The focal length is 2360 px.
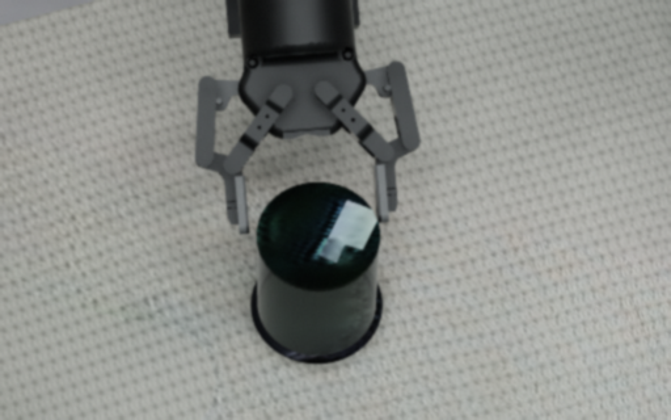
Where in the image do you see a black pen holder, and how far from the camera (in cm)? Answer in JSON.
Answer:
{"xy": [334, 247], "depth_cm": 153.9}

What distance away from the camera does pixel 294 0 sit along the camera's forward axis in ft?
4.998

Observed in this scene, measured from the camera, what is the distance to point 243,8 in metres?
1.545

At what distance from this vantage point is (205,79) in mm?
1545

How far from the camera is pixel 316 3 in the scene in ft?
5.006

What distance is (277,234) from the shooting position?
60.80 inches

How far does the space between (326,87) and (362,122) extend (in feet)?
0.107

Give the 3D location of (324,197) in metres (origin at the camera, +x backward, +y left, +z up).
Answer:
(-1.559, 0.007, 0.008)

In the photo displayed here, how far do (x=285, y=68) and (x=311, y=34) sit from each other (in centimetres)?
3.6

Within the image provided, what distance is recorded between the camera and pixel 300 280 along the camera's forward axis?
1527 mm

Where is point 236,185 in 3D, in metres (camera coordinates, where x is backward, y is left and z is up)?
(-1.544, 0.065, 0.016)

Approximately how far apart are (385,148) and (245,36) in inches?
4.63

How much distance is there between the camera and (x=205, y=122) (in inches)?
60.78

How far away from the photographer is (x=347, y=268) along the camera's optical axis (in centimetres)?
153.2
